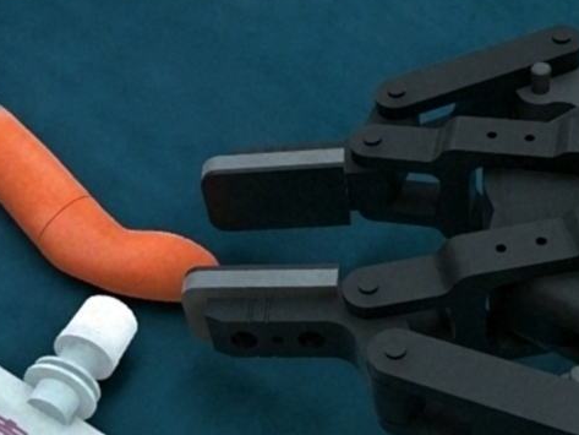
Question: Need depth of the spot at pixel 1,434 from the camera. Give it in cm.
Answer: Maybe 23.5 centimetres.

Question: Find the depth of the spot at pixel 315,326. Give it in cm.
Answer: It's roughly 25.3 centimetres from the lens.

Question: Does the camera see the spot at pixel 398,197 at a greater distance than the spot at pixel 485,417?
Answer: Yes.

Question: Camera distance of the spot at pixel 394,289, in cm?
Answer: About 24.9 centimetres.

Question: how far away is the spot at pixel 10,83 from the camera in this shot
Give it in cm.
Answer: About 32.5 centimetres.

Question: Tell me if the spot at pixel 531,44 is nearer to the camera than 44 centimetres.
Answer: Yes.

